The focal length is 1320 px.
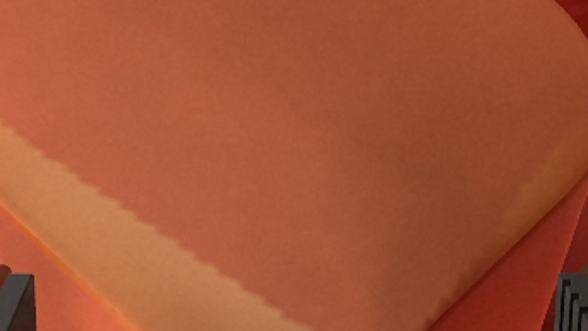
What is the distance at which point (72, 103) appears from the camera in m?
0.21

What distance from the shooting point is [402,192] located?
0.20 m

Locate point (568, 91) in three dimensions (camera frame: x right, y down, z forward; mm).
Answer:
(43, -12, 211)

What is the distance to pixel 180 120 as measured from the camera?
0.673ft

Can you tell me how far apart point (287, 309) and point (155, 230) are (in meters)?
0.02

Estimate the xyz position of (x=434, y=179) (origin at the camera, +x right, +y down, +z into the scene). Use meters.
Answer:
(0.021, 0.002, 0.200)

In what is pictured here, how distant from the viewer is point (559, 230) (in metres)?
0.21

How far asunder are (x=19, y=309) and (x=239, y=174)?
0.05 m

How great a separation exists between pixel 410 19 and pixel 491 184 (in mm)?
35

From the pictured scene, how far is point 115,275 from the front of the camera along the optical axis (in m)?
0.19

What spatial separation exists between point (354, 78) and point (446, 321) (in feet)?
0.15

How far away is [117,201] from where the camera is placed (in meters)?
0.20

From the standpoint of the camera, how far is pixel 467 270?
190mm

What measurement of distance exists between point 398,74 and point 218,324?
0.05 metres

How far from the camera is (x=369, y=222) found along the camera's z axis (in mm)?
195

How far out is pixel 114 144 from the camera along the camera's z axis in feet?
0.66

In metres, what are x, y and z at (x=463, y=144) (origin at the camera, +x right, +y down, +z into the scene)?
(0.026, -0.003, 0.204)
